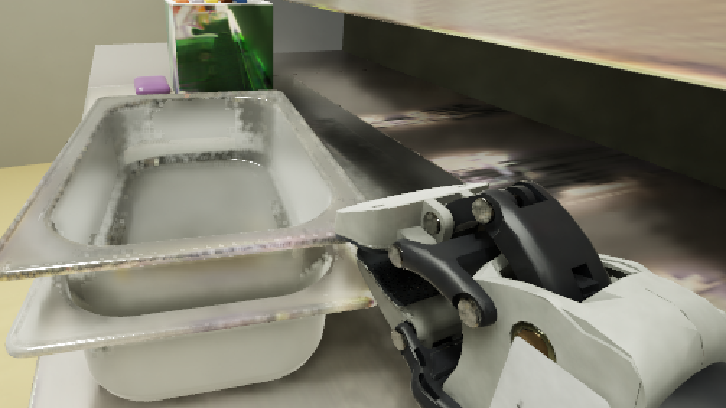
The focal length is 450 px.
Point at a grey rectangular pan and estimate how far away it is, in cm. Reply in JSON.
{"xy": [280, 335], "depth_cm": 22.9}
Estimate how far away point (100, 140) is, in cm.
33.5
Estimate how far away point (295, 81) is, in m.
0.933
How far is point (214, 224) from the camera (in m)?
0.331
